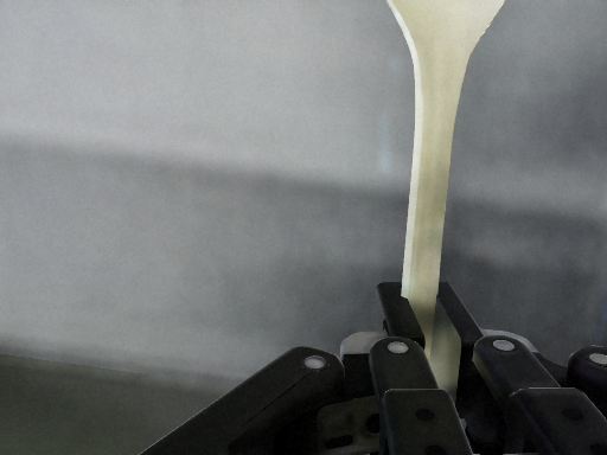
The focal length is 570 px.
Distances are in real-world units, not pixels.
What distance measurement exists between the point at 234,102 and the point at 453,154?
87mm

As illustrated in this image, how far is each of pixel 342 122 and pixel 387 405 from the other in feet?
0.466

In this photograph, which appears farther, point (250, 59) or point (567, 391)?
point (250, 59)

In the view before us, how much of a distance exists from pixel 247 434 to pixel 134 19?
0.573 feet

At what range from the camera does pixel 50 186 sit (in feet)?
0.763

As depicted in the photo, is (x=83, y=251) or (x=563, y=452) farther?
(x=83, y=251)

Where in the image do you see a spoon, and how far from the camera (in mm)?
[447, 26], 135 mm

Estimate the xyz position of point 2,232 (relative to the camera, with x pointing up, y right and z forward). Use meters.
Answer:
(-0.002, -0.125, 0.238)

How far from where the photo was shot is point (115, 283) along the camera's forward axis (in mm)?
240

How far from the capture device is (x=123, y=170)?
0.230 m

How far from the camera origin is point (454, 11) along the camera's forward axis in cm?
13.5

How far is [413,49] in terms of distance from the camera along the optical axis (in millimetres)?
131

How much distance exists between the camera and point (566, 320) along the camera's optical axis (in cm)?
23.3

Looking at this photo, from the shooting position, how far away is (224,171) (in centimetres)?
22.7

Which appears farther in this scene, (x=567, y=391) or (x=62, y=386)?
(x=62, y=386)

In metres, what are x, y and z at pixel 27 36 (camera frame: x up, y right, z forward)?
(0.074, -0.106, 0.221)

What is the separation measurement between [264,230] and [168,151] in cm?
4.9

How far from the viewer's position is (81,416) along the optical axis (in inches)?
8.41
